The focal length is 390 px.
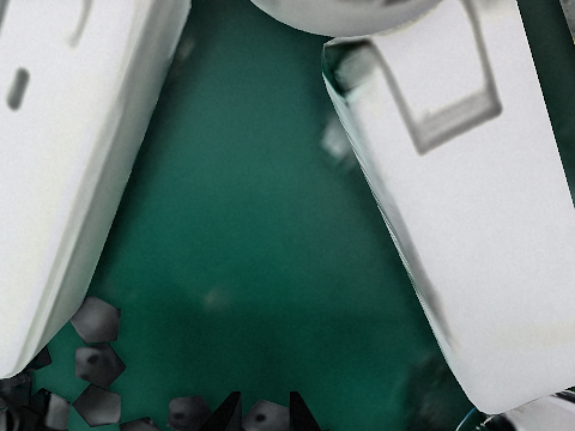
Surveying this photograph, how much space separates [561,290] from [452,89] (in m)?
0.058

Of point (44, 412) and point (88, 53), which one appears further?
point (44, 412)

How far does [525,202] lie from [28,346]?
0.404 ft

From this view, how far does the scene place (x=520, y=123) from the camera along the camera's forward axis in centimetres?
8.5

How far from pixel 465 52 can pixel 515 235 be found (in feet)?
0.145

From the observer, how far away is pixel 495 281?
96 mm

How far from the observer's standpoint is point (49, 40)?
2.82 inches

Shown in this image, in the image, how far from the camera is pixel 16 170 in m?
0.078

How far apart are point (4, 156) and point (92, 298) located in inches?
2.59

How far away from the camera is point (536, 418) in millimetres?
103

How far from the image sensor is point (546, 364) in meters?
0.104

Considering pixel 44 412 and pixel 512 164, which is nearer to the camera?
pixel 512 164

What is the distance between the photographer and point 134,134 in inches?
4.02

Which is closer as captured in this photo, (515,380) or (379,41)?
(379,41)

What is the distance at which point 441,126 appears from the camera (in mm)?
85

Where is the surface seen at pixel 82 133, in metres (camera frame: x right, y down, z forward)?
(-0.041, -0.016, 0.077)

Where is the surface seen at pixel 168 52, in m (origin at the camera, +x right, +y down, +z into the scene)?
(-0.031, -0.042, 0.100)
